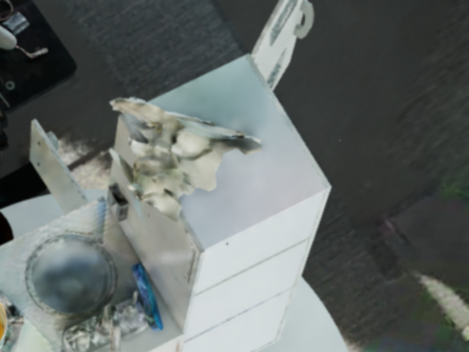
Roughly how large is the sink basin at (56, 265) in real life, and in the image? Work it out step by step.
Actual size ≈ 16.6 cm
Edge pixels: (25, 276), (117, 276)
Size in the image = 117 − 25 = 92 px
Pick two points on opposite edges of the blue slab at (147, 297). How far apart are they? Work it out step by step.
Actual size ≈ 12.5 cm
Edge pixels: (137, 263), (157, 331)
Size in the image = √((157 − 137)² + (331 − 263)²) = 71 px
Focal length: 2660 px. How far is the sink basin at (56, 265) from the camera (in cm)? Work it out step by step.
Distance = focal length × actual size / size in the image = 2660 × 16.6 / 92 = 480.0 cm
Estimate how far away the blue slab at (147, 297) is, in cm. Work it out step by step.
Distance = focal length × actual size / size in the image = 2660 × 12.5 / 71 = 468.3 cm
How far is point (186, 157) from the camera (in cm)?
442.3
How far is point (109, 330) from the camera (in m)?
4.72
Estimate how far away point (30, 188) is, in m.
6.01
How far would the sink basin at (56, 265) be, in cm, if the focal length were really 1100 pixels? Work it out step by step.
Distance = focal length × actual size / size in the image = 1100 × 16.6 / 92 = 198.5 cm
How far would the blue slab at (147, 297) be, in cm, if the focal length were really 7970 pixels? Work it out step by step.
Distance = focal length × actual size / size in the image = 7970 × 12.5 / 71 = 1403.2 cm
